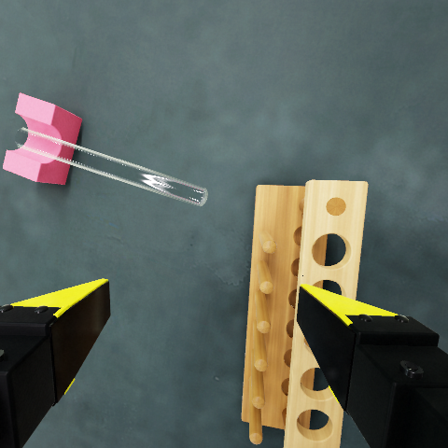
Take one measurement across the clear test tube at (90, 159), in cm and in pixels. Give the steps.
True size ≈ 19.9 cm
Edges: (14, 135), (207, 198)
Apparent size = sqrt((207 - 14)^2 + (198 - 135)^2) = 203 px
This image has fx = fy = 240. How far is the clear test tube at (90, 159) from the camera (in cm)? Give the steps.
Distance = focal length * true size / apparent size = 240 * 19.9 / 203 = 23.5 cm
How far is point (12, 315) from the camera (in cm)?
7.0
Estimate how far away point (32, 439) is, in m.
0.316
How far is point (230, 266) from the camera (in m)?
0.249
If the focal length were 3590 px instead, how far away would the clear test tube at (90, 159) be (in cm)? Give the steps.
Distance = focal length * true size / apparent size = 3590 * 19.9 / 203 = 351.9 cm
